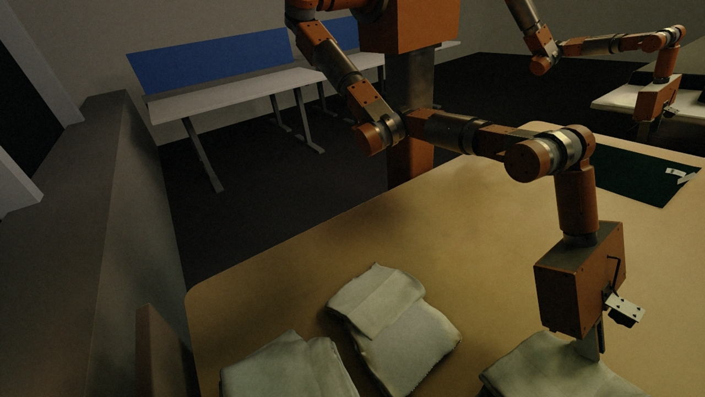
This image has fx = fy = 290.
Input: Determine the distance from the spot at (343, 205) to the dark green sheet near (621, 179).
Output: 63.1 in.
Input: Determine the distance from the spot at (544, 55) to the folded towel near (425, 324).
Output: 41.7 in.
Input: Determine the distance from the spot at (483, 277) to the spot at (634, 284).
Output: 11.5 in.
Input: Determine the distance from the spot at (650, 294) to the spot at (642, 172).
Output: 20.8 in.
Input: What is the depth value of the spot at (483, 277)?
Output: 25.5 in.
Input: For the dark green sheet near (621, 179) and the folded towel near (425, 324), which is farther from the camera?
Output: The dark green sheet.
